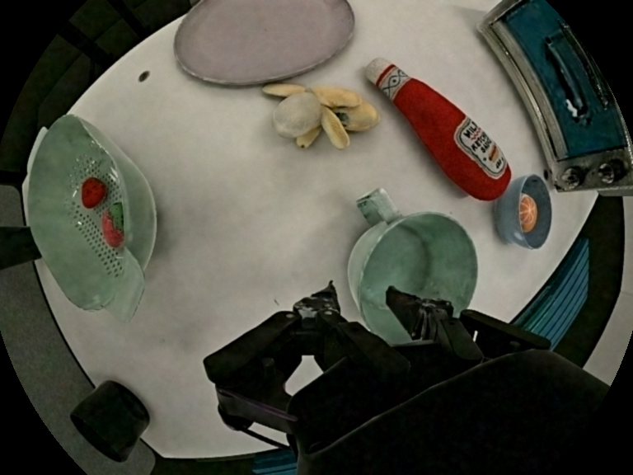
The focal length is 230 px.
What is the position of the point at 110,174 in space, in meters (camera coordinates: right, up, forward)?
(-0.293, 0.090, 0.221)

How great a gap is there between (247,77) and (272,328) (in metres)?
0.286

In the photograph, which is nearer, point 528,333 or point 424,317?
point 528,333

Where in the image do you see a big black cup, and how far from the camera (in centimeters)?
(115, 397), 21.0 centimeters

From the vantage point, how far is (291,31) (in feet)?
0.736

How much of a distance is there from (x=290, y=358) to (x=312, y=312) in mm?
30

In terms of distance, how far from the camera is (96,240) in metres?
0.222

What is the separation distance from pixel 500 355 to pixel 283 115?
0.225 meters

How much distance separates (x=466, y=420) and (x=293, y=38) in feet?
1.198

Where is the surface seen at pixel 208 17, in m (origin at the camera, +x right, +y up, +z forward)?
(-0.172, 0.349, 0.209)

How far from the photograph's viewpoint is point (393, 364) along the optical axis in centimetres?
5.4

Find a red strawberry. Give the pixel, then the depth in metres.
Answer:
(91, 185), 0.190 metres

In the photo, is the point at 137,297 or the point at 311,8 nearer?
the point at 137,297

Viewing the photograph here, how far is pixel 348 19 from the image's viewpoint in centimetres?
22.5

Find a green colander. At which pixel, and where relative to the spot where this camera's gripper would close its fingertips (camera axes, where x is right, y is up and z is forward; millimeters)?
(82, 289), offset (-321, -15, -27)

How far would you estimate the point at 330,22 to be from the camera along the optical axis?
227 millimetres

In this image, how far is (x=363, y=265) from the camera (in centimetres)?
17.2

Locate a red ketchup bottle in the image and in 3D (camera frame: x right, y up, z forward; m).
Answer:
(417, 102), at (0.112, 0.149, 0.204)

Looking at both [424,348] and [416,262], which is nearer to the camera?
[424,348]

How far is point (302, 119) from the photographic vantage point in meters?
0.186

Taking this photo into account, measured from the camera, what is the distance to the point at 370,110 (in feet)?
0.693
